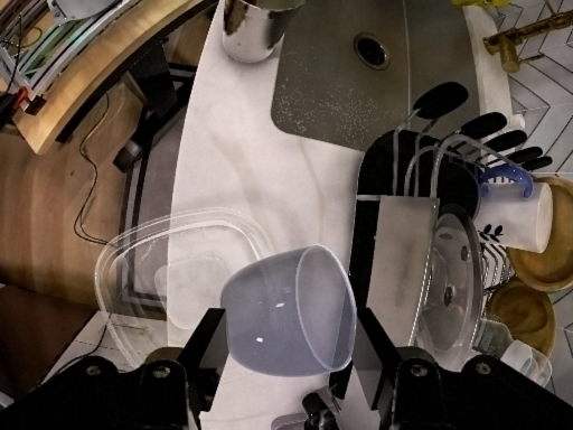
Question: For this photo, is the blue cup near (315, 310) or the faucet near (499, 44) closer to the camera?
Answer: I'd say the blue cup.

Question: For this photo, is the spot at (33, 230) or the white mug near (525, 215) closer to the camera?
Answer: I'd say the white mug near (525, 215).

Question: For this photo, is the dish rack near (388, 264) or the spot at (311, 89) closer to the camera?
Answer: I'd say the dish rack near (388, 264).

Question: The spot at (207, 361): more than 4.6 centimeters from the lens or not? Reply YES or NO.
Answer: YES

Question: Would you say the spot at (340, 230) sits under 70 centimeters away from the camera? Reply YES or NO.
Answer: YES

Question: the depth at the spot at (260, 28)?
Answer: Depth: 164 millimeters.

